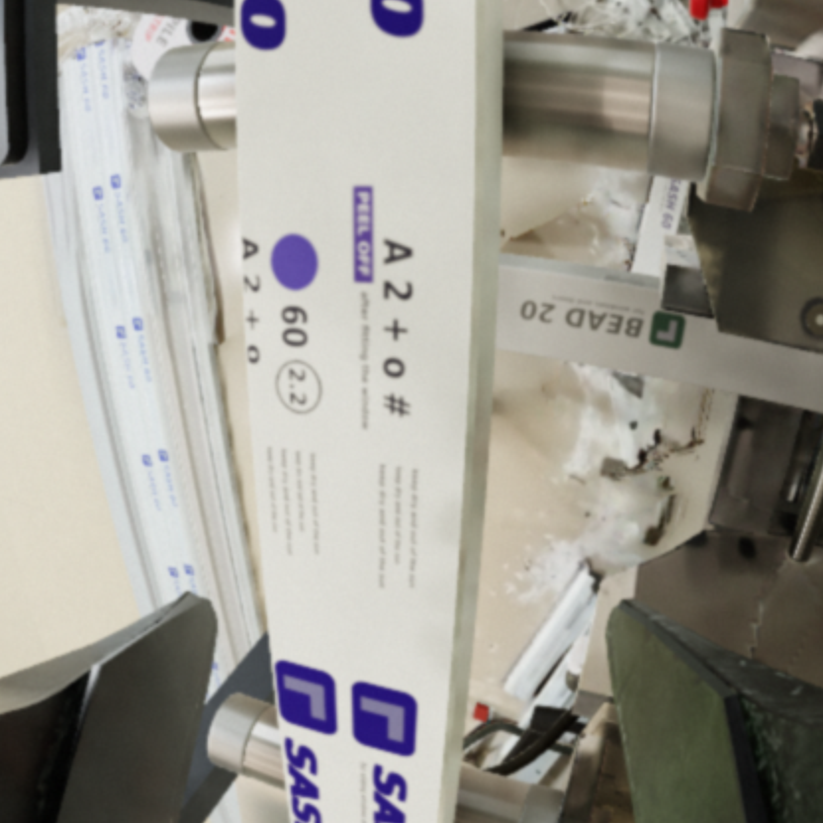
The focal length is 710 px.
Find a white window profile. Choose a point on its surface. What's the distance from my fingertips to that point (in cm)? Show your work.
Where the fingertips would meet: at (407, 596), depth: about 14.3 cm
White window profile: at (386, 182), depth: about 13.7 cm
Forward = object depth - fingertip depth = 13.7 - 14.3 = -0.6 cm
Right of the fingertips: about -0.4 cm
Down from the fingertips: about -8.5 cm
Total distance = sqrt(forward^2 + right^2 + down^2) = sqrt((-0.6)^2 + (-0.4)^2 + (-8.5)^2) = 8.5 cm
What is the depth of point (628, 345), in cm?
31.6
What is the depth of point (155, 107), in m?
0.170
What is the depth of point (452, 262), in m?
0.139
